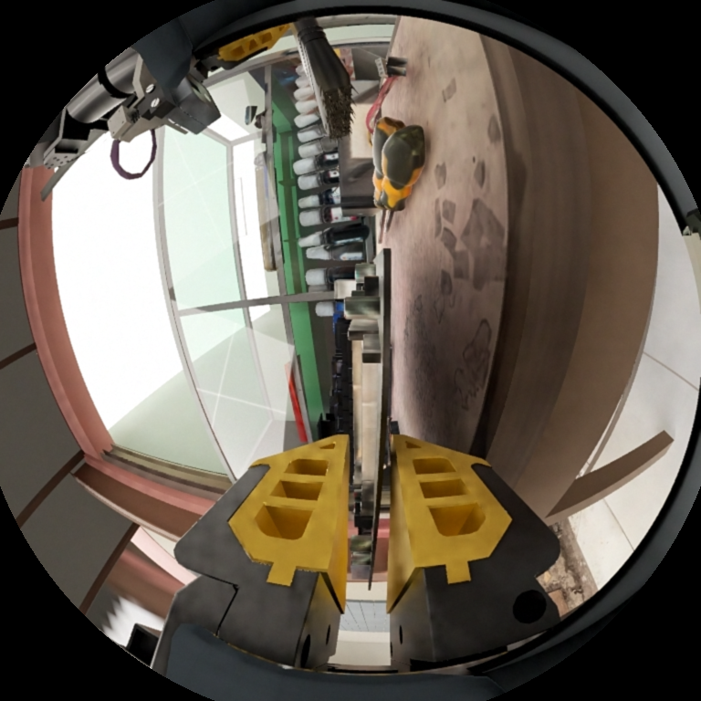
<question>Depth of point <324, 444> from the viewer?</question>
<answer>~0.079 meters</answer>
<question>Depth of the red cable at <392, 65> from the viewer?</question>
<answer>~0.096 meters</answer>
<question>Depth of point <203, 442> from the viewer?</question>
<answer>~1.165 meters</answer>
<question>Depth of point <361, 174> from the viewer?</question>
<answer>~0.282 meters</answer>
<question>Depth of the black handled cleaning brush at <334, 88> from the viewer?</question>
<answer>~0.070 meters</answer>
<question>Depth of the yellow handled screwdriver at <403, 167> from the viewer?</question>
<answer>~0.140 meters</answer>
